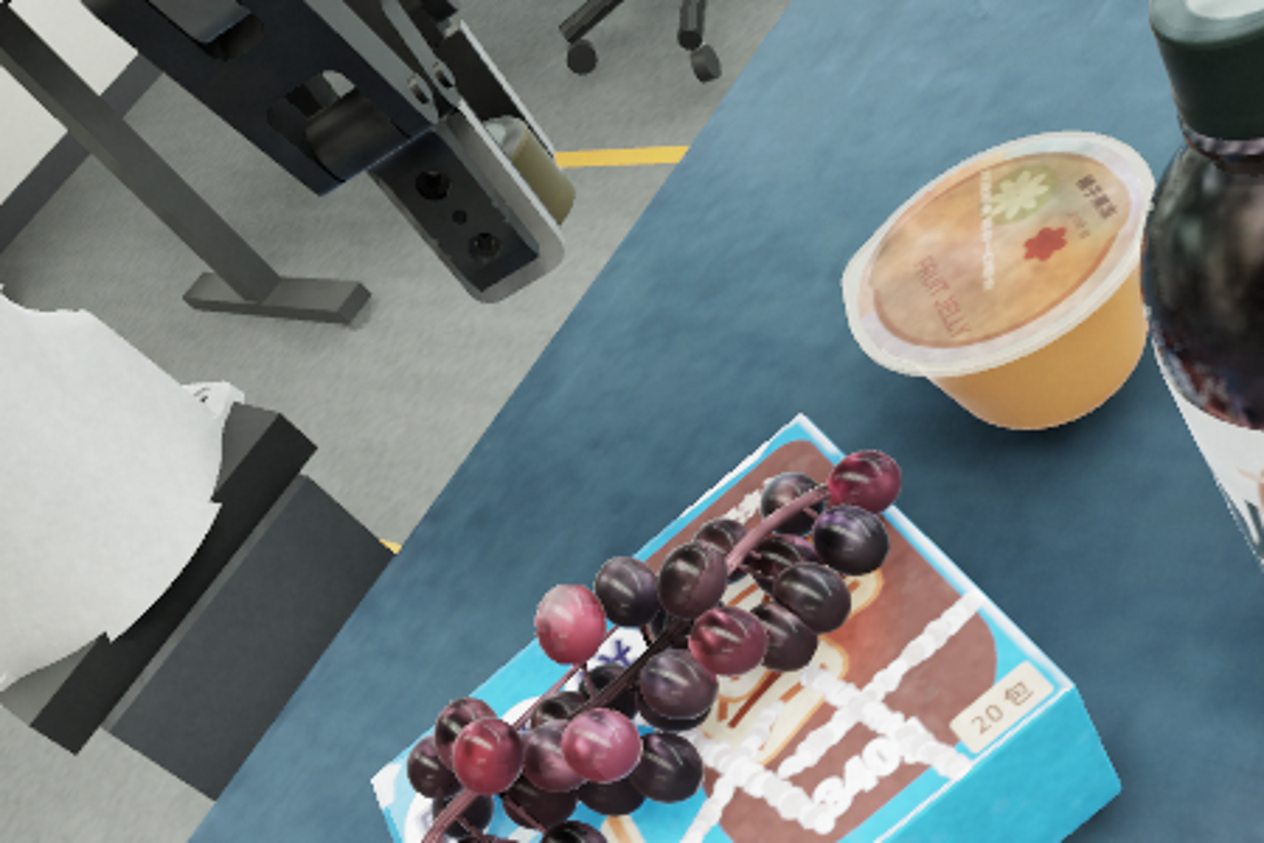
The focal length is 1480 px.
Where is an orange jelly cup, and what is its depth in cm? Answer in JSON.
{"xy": [990, 299], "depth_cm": 40.3}
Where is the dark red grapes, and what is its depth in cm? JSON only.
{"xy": [554, 776], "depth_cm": 34.8}
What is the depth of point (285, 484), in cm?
67.6
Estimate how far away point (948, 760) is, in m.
0.326
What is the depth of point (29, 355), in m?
0.608
